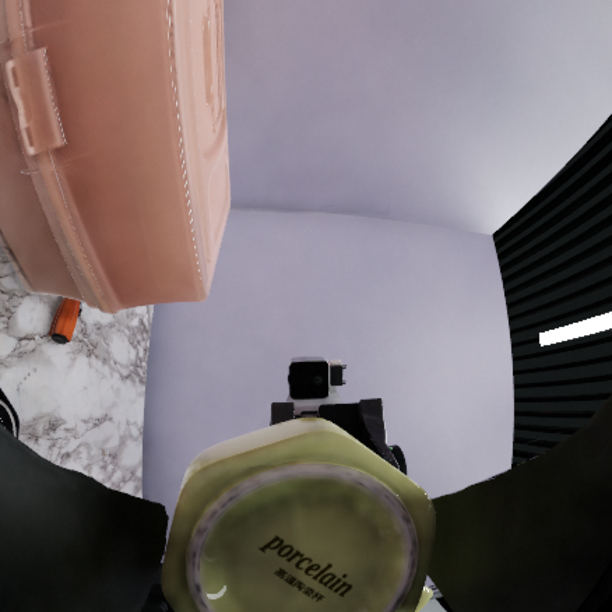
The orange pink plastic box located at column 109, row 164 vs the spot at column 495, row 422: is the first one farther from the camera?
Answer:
Nope.
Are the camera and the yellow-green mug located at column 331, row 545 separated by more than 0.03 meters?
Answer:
Yep.
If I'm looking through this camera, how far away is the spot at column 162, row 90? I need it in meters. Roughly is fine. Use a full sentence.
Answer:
Looking through the camera, the spot at column 162, row 90 is about 0.14 meters away.
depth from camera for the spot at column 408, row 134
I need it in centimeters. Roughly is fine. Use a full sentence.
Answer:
The camera is separated from the spot at column 408, row 134 by 53 centimeters.
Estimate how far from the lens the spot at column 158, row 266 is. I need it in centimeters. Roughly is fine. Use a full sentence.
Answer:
The range from the camera to the spot at column 158, row 266 is 24 centimeters.
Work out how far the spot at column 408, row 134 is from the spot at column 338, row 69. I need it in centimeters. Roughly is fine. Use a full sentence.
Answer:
The straight-line distance between the spot at column 408, row 134 and the spot at column 338, row 69 is 20 centimeters.
